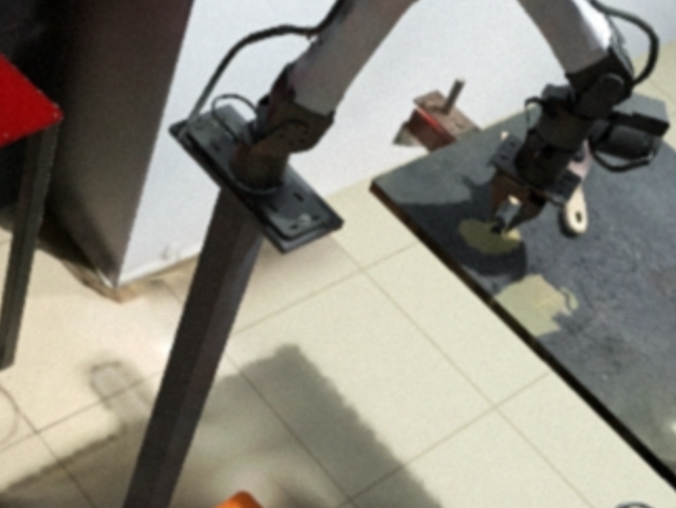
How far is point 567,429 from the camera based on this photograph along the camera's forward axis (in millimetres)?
2506

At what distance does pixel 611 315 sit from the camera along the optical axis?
1.500 meters

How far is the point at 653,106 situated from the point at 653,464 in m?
0.390

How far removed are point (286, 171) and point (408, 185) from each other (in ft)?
0.577

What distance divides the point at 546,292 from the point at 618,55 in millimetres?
327

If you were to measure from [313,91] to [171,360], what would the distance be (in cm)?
55.6

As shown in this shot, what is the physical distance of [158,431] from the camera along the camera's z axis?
6.017 ft

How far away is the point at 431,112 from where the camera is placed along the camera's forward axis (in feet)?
5.543

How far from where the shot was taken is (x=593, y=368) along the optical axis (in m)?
1.433

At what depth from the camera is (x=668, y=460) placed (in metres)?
1.372

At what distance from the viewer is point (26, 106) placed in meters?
1.778

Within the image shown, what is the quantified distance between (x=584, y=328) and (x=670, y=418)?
140 mm

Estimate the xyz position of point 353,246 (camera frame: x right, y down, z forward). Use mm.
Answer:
(33, -16, 2680)

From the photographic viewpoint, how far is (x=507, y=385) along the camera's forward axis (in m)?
2.539

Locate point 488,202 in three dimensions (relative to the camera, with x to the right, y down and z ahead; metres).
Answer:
(0.188, -0.065, 1.576)

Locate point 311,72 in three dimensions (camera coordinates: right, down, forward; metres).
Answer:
(-0.028, -0.193, 1.317)

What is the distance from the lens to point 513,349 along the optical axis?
8.563 feet

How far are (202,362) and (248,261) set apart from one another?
20.1cm
